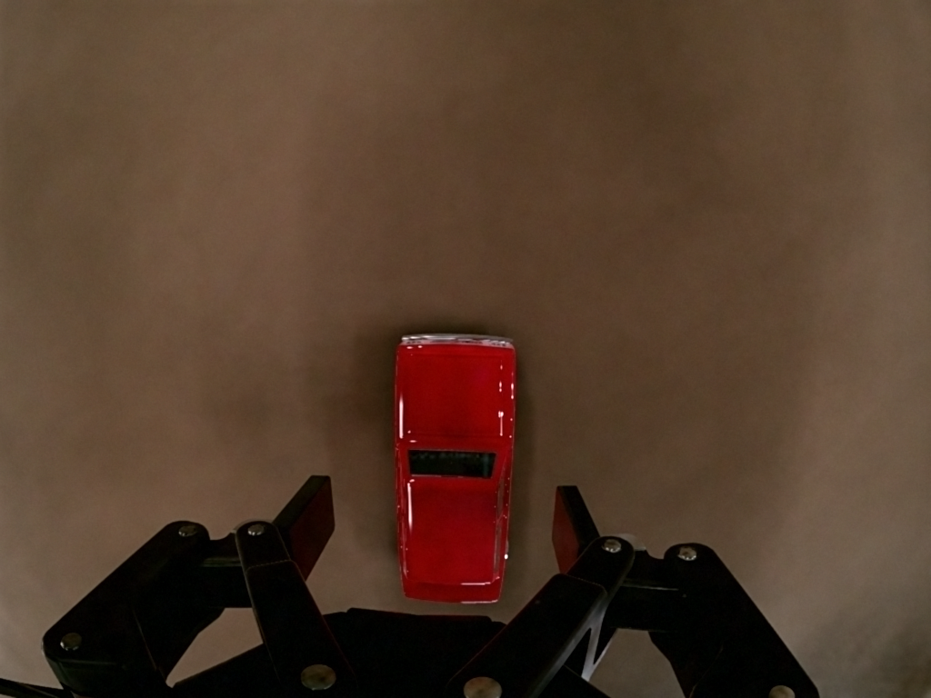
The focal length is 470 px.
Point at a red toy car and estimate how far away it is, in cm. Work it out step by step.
Location: (449, 385)
Opposite edges: (395, 468), (511, 468)
Apparent span = 511 − 395 = 116 px
Real span ≈ 4.2 cm
Depth = focal length × real span / apparent span = 470 × 4.2 / 116 = 17.0 cm
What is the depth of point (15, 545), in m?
0.222
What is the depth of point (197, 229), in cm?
18.0
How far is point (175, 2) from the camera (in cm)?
16.1
